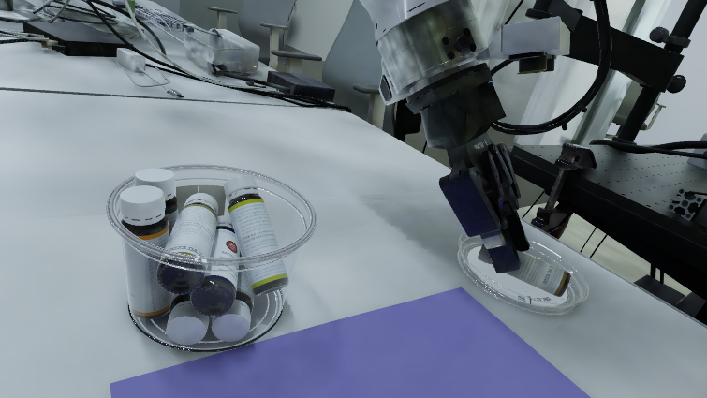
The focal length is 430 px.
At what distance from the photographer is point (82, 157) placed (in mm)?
422

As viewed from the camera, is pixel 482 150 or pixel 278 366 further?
pixel 482 150

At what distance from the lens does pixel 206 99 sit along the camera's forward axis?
0.705 metres

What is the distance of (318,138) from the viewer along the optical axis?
0.654m

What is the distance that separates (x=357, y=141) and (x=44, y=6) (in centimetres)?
92.3

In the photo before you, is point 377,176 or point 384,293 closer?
point 384,293

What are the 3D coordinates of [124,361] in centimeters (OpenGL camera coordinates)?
(-12.2, -8.6, -22.6)

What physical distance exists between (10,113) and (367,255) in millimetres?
436

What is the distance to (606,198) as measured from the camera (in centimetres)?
54.0

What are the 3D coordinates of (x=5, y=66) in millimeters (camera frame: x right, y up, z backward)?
(-514, 196, -627)

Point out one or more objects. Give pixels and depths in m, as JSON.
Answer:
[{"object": "white box", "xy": [227, 44], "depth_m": 0.971}, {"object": "white bottle", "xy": [533, 276], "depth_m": 0.378}]

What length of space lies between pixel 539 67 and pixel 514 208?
141mm

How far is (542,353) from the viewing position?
310 millimetres

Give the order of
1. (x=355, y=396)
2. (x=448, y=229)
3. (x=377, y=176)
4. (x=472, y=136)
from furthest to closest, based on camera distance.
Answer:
1. (x=377, y=176)
2. (x=448, y=229)
3. (x=472, y=136)
4. (x=355, y=396)

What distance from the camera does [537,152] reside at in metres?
0.630

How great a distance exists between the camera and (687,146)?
677mm

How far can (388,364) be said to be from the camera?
0.264 meters

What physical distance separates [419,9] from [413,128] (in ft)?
4.707
